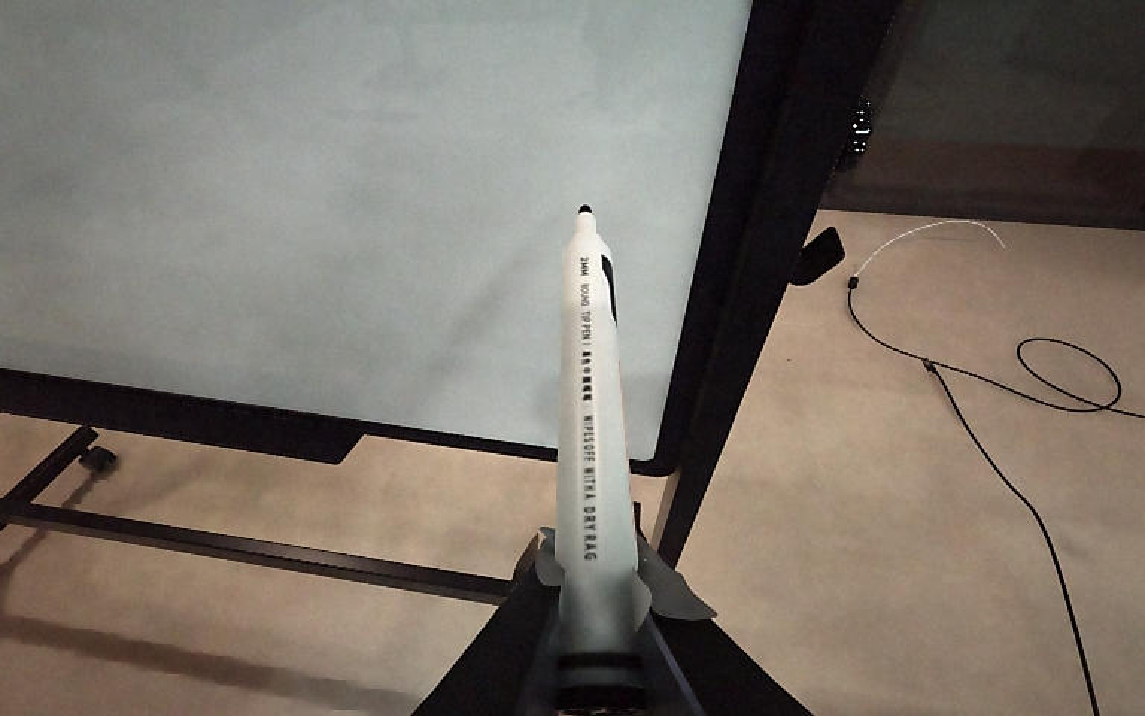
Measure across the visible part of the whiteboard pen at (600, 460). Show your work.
Real size ≈ 1.4 cm
Edges: (557, 460), (629, 460)
Apparent size = 629 − 557 = 72 px
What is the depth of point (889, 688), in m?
0.796
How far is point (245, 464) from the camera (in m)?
1.109
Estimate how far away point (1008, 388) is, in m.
1.244
